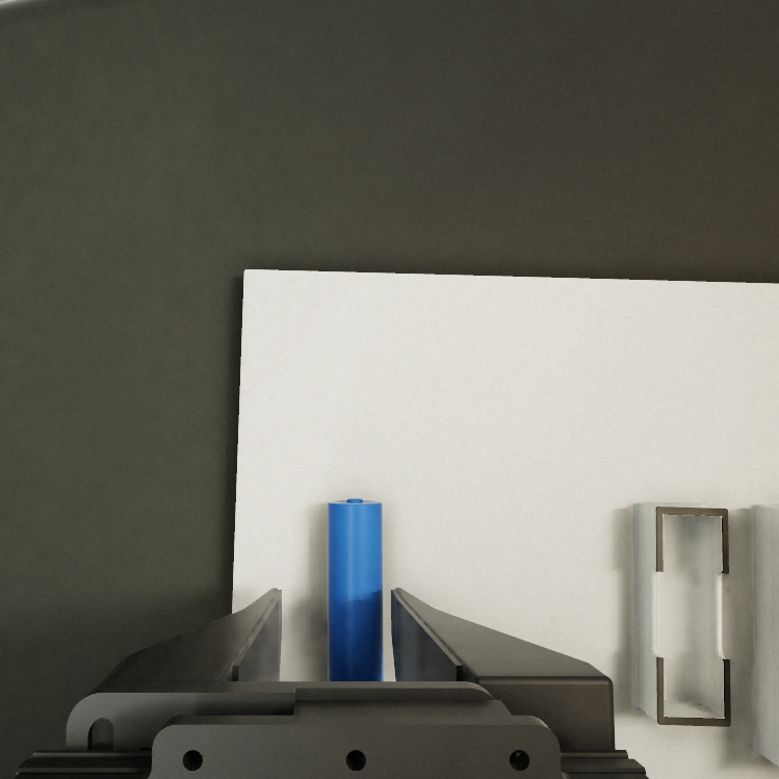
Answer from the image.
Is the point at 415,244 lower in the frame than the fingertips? No.
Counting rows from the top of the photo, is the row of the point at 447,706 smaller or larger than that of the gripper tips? Larger.
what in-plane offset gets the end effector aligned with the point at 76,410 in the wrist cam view Left 0.074 m and up 0.053 m.
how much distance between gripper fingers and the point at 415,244 0.106 m.
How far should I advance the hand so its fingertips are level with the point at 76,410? 0.019 m.
